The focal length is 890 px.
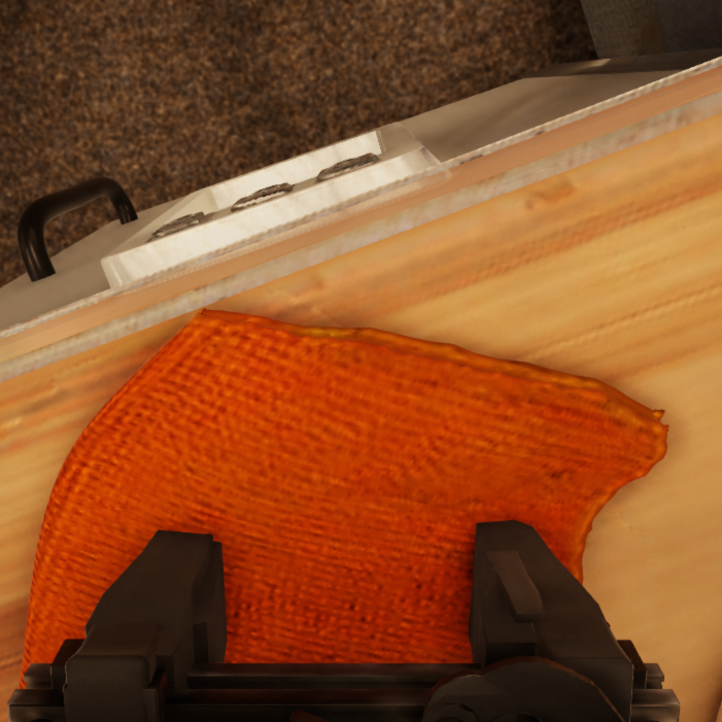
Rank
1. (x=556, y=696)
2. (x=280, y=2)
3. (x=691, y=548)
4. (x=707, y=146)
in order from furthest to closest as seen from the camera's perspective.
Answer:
(x=280, y=2) > (x=691, y=548) > (x=707, y=146) > (x=556, y=696)

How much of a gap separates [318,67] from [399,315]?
0.532 m

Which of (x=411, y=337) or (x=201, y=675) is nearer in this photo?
(x=201, y=675)

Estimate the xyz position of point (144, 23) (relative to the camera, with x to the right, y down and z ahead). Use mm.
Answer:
(-157, -245, 645)

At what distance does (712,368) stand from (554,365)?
31 mm

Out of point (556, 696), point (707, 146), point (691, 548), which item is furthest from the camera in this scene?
point (691, 548)

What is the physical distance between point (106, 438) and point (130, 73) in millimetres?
553

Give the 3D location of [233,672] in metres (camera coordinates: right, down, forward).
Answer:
(-0.020, 0.048, 0.138)

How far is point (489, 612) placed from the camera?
14.1 cm

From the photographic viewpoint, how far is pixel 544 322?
0.557 feet

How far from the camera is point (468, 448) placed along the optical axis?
0.164 meters

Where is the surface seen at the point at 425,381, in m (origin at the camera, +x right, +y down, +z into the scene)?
(0.012, 0.004, 0.162)

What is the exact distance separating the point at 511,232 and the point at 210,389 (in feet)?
0.204

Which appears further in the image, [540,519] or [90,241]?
[90,241]

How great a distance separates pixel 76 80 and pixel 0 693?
0.557m

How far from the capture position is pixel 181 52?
25.64 inches

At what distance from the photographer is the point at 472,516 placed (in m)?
0.168

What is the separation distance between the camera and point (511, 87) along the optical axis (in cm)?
58.9

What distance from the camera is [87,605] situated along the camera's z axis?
17.3 centimetres

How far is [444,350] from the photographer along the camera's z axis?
0.166 metres

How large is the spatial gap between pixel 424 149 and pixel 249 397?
0.131m

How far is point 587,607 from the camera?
0.469ft

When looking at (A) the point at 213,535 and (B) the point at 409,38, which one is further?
(B) the point at 409,38
